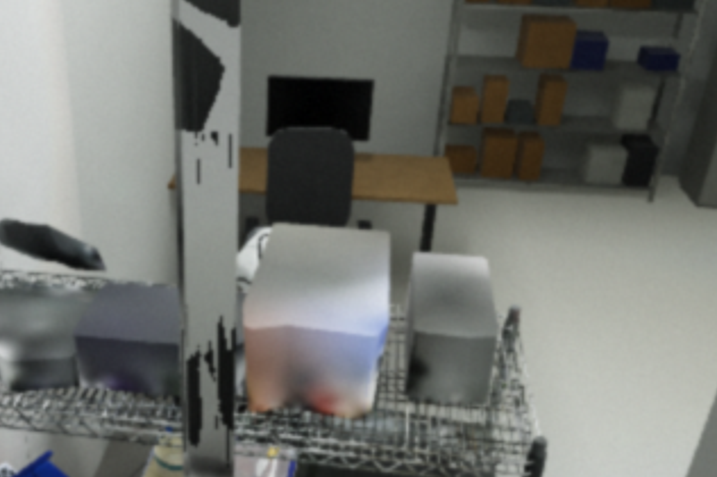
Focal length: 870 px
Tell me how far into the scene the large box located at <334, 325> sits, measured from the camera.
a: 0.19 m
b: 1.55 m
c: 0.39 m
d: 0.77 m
b
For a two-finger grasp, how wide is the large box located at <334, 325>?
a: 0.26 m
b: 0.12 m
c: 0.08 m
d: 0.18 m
a
